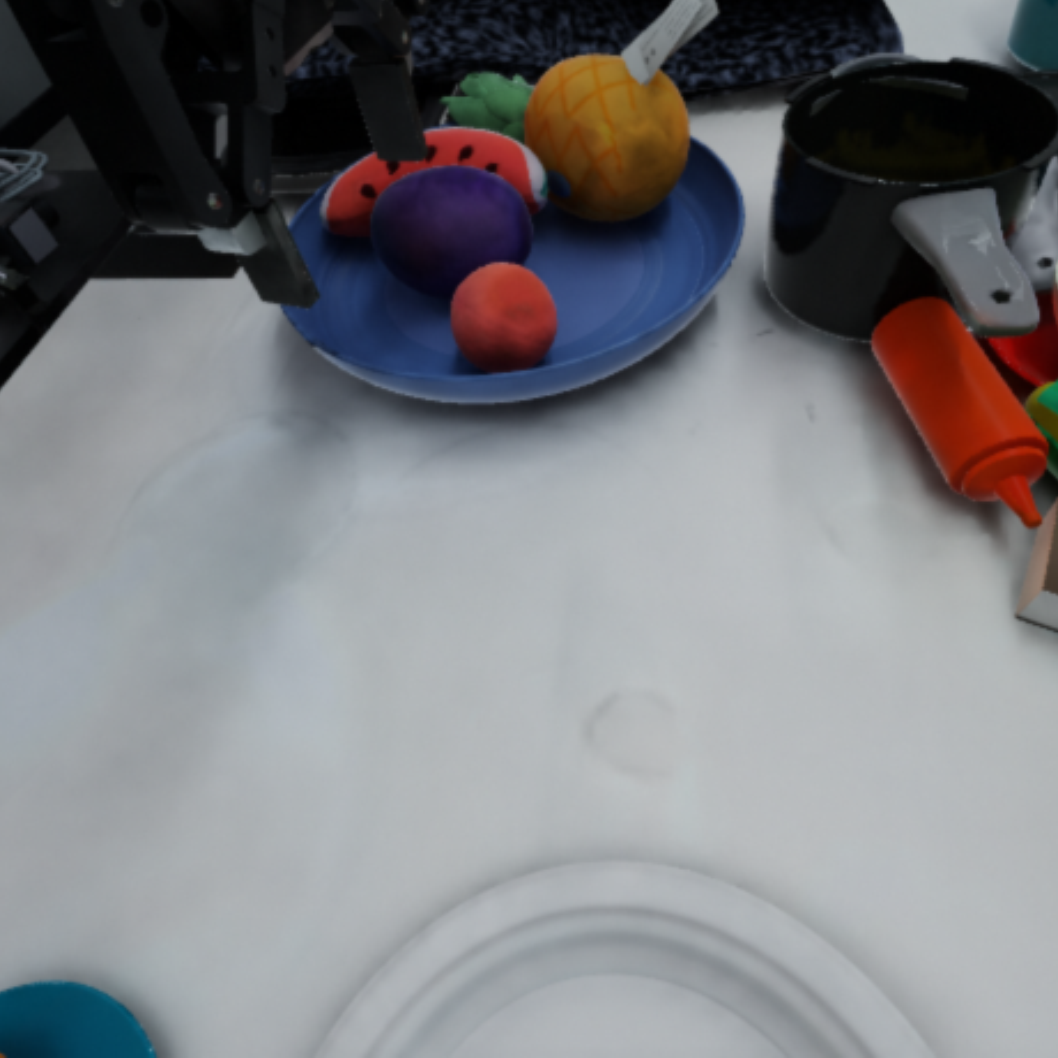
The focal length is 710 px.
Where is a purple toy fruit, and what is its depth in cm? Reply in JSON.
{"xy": [447, 244], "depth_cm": 34.6}
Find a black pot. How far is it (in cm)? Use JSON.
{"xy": [845, 203], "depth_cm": 29.1}
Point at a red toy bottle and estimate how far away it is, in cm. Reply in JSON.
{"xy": [978, 468], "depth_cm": 26.2}
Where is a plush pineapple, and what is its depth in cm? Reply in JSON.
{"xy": [640, 143], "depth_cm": 35.7}
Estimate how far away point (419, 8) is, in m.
0.264
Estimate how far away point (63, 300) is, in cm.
54.7
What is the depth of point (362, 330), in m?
0.388
